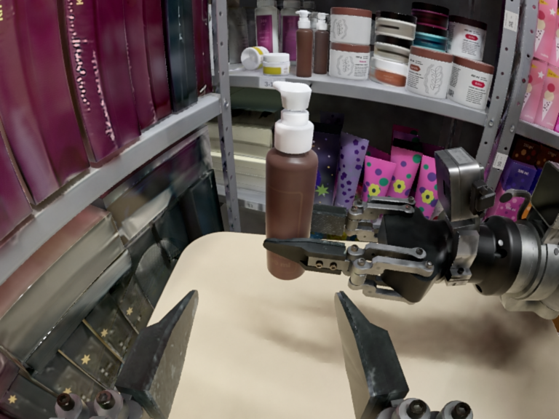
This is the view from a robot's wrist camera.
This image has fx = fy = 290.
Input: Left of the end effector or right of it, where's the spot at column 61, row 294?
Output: left
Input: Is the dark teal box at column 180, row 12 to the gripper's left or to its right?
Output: left
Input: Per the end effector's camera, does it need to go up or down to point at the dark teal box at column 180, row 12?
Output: up
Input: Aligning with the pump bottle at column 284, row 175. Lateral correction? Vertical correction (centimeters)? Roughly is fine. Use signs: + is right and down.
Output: [+1, -4]
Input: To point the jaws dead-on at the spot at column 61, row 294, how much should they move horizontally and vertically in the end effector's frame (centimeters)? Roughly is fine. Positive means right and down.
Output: [-25, +11]
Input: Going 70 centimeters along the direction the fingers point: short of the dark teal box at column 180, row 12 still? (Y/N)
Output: N
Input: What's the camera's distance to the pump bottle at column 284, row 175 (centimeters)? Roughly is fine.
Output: 17
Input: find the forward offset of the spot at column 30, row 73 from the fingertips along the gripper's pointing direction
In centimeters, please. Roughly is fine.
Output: 9
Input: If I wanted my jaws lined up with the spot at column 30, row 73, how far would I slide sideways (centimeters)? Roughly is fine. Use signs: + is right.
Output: -20
